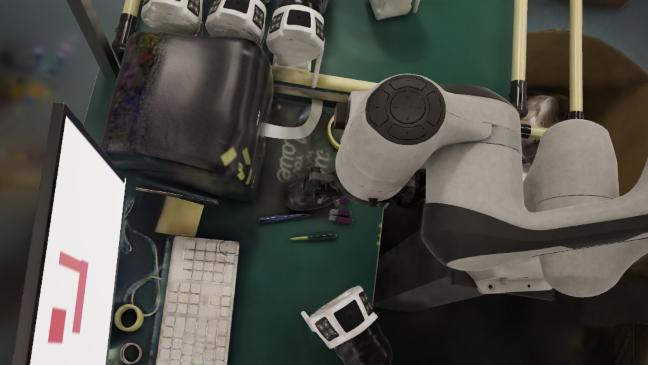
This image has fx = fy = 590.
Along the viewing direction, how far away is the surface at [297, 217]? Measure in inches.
44

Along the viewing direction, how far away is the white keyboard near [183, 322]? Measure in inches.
41

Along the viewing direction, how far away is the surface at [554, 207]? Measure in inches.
32

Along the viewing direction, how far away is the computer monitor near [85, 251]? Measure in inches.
32

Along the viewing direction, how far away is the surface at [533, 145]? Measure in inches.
73

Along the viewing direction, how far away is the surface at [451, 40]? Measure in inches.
49

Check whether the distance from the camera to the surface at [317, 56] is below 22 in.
Nope

